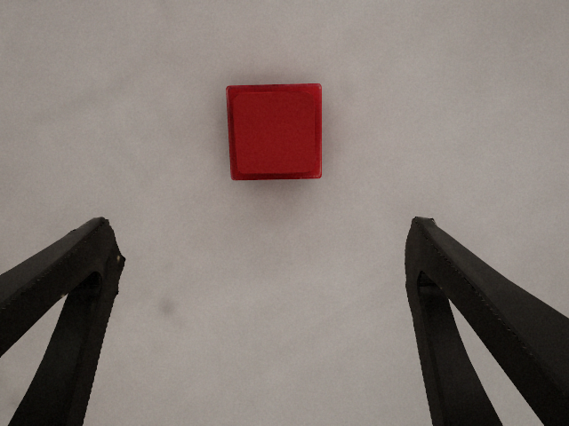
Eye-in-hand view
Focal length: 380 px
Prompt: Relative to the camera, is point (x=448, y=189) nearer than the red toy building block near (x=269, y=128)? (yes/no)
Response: no

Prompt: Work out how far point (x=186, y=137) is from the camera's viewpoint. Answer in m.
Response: about 0.17 m

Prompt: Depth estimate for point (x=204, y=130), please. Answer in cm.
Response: about 16 cm

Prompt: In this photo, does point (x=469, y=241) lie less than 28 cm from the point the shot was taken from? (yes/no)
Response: yes

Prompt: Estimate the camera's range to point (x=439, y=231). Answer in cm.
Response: about 9 cm

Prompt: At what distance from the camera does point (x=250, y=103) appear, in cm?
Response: about 12 cm

